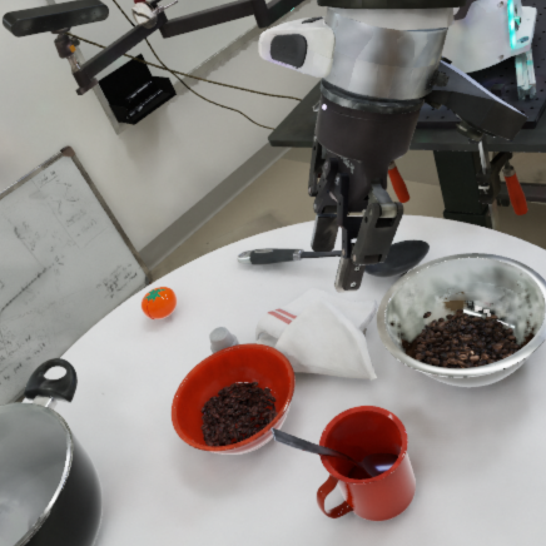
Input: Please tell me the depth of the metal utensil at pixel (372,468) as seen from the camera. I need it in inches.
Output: 28.0
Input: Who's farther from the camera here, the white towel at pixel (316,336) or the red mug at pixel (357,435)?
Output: white towel
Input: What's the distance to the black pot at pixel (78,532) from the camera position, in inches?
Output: 29.0
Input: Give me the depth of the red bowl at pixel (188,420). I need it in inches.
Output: 32.9
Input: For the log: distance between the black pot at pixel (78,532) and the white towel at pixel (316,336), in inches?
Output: 14.2
